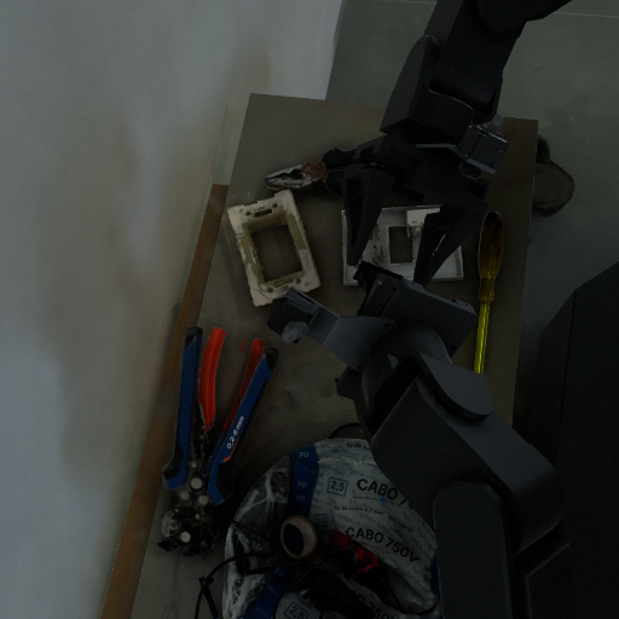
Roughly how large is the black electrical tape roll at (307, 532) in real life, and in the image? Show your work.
True span ≈ 4.4 cm
Opposite edges: (271, 547), (316, 530)
Apparent span = √((316 - 271)² + (547 - 530)²) = 48 px
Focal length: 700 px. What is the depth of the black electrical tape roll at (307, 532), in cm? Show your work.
Distance from the camera = focal length · true span / apparent span = 700 · 4.4 / 48 = 64.2 cm
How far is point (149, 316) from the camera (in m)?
0.673
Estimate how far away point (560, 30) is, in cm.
140.6
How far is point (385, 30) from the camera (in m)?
1.441
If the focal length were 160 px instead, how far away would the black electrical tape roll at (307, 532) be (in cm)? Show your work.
Distance from the camera = focal length · true span / apparent span = 160 · 4.4 / 48 = 14.7 cm
